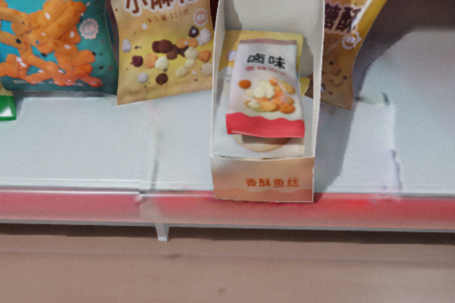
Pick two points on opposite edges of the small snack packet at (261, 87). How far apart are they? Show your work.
Actual span ≈ 7.0 cm
Endpoints: (230, 87), (298, 87)
Apparent span = 298 − 230 = 68 px
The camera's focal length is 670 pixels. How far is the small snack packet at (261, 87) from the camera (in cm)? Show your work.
Depth = focal length × actual span ÷ apparent span = 670 × 7.0 ÷ 68 = 69.0 cm
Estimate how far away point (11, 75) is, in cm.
79.3
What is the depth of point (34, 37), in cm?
74.6
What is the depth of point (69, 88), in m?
0.804
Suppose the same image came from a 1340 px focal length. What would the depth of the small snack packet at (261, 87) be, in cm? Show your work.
Depth = focal length × actual span ÷ apparent span = 1340 × 7.0 ÷ 68 = 137.9 cm
